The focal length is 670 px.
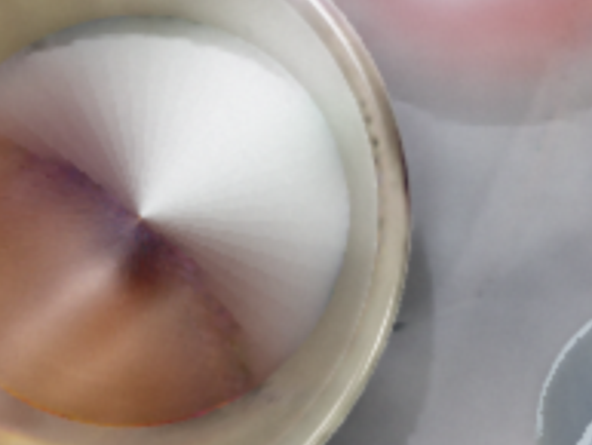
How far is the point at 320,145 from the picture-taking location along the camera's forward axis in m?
0.300

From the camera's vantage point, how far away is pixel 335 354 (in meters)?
0.268

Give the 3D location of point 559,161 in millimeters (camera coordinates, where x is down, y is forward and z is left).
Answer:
(-29, 300, -125)

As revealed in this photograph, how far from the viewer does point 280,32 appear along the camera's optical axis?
0.285 metres

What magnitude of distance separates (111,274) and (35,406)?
60mm

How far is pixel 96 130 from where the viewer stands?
0.325 meters

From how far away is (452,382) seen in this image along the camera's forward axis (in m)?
0.315

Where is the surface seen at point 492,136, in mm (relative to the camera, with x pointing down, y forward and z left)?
(-41, 308, -94)

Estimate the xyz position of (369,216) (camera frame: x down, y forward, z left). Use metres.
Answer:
(-0.003, 0.273, -0.032)

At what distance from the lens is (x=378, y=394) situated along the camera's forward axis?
0.325 metres

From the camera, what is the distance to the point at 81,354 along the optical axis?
0.327m

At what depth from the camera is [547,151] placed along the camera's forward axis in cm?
30.1

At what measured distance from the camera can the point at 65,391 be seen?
0.329 meters
